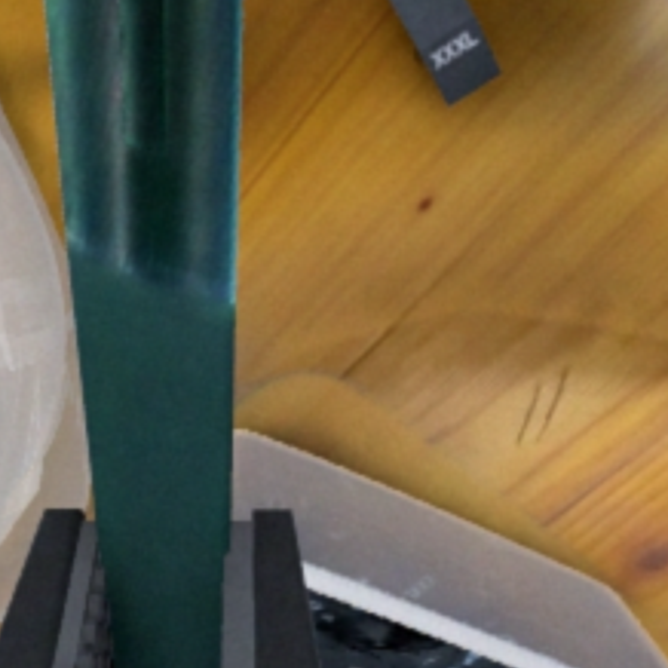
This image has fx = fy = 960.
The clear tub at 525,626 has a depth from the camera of 24.1 cm.
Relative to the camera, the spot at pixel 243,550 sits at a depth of 10.0 cm.
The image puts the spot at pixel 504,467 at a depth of 28.5 cm.
